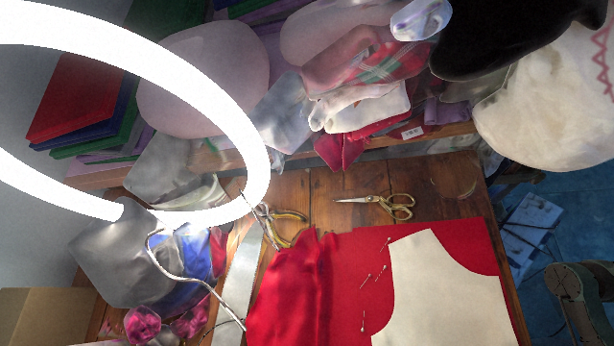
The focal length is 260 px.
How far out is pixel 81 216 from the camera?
92.2 cm

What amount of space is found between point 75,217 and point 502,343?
125.0 cm

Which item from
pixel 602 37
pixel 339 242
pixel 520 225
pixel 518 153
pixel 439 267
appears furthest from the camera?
pixel 520 225

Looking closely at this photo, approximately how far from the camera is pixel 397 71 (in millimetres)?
380

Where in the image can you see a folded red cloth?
(343, 152)

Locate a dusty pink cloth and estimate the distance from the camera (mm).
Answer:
[371,58], 360 mm

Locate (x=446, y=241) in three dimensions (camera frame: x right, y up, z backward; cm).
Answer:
(29.8, -14.6, -55.2)

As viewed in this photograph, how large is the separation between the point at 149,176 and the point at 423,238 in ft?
2.124

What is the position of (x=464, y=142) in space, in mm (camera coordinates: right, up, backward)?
(388, 74, -636)

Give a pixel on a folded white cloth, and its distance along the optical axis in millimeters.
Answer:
(348,110), 470 millimeters

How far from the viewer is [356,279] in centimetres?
57.7

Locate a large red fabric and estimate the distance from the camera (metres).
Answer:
(289, 303), 0.559 metres

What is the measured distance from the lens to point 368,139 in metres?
0.555

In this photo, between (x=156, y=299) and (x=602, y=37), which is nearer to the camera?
(x=602, y=37)

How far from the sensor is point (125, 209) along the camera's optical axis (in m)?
0.599

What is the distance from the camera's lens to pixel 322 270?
585mm

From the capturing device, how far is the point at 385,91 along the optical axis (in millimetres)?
396

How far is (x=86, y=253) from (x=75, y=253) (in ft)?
0.215

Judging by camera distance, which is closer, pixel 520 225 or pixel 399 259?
pixel 399 259

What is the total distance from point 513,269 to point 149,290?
115.5 centimetres

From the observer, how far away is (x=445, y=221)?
568 millimetres
